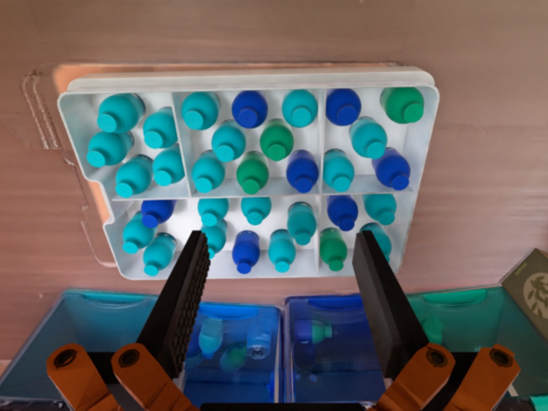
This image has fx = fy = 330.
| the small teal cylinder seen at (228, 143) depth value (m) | 0.23 |
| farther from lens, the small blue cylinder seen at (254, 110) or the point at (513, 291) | point at (513, 291) |
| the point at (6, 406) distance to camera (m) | 0.26 |
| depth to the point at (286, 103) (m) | 0.23 |
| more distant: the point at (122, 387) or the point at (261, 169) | point at (261, 169) |
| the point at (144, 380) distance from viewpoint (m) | 0.09 |
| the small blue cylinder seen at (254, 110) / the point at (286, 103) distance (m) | 0.02 |
